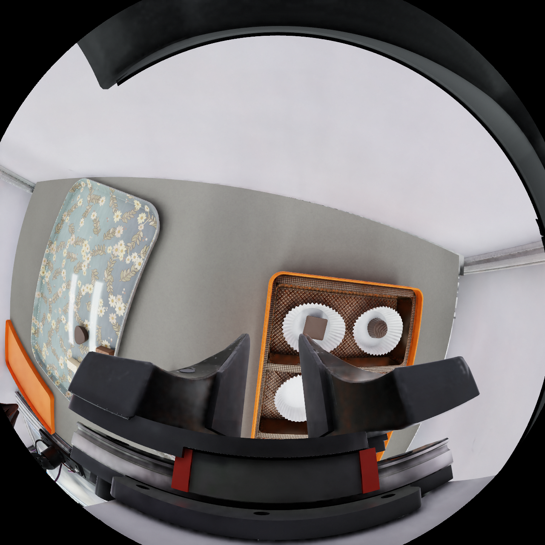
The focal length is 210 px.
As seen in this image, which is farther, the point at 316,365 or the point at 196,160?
the point at 196,160

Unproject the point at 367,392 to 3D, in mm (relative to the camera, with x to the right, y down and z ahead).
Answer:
(22, 28, 40)

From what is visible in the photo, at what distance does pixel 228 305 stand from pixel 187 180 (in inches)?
8.27

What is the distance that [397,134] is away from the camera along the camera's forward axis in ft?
0.409

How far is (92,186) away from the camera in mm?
277

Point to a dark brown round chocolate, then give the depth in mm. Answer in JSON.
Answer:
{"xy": [375, 326], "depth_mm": 244}

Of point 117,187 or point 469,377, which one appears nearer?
point 469,377

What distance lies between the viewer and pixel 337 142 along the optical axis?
161 mm

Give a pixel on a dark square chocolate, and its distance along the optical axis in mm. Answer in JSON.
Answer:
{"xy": [317, 324], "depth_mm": 243}

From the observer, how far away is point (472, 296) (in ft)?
0.943

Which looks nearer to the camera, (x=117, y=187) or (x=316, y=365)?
(x=316, y=365)

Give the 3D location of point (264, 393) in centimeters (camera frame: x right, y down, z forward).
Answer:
(-1.1, 16.4, 25.0)

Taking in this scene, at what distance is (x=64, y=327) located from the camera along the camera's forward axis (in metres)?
0.251

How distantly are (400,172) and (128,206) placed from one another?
38.6 cm

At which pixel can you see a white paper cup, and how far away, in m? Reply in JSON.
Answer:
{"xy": [391, 334], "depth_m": 0.254}

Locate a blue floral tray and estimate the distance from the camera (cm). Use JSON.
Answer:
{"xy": [97, 239], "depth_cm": 26.9}

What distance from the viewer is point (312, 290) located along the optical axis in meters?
0.264

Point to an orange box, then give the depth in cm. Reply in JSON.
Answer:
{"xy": [417, 322], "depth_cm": 22.2}

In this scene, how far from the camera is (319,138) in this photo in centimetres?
16.2

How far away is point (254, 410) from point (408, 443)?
34.7 centimetres

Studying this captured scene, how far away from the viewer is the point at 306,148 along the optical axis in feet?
0.596

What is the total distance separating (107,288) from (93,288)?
0.123 feet
